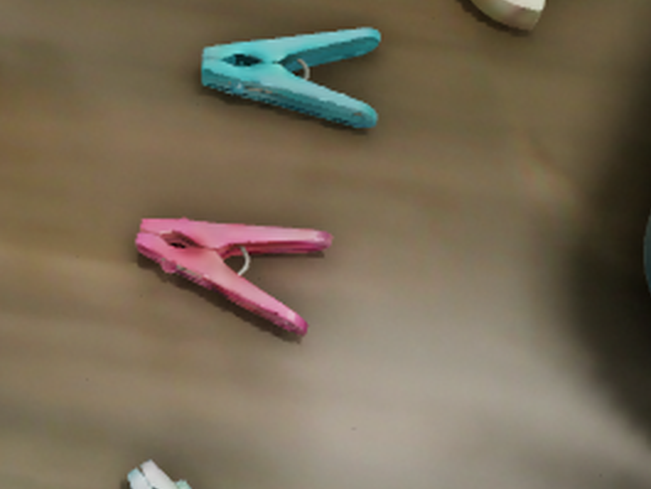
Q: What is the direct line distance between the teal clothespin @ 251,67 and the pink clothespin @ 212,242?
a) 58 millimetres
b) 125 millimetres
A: a) 58 millimetres
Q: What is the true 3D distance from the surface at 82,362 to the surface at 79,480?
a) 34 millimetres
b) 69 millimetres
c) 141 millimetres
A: a) 34 millimetres
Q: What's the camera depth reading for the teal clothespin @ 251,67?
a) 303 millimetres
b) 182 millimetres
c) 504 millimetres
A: a) 303 millimetres
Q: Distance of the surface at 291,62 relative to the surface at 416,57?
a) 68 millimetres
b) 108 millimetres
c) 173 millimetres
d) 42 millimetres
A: d) 42 millimetres
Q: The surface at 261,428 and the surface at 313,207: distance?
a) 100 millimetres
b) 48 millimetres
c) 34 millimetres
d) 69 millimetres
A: d) 69 millimetres
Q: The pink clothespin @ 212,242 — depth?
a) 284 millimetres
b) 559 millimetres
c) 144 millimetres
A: a) 284 millimetres
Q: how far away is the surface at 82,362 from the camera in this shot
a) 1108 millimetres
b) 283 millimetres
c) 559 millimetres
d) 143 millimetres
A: b) 283 millimetres
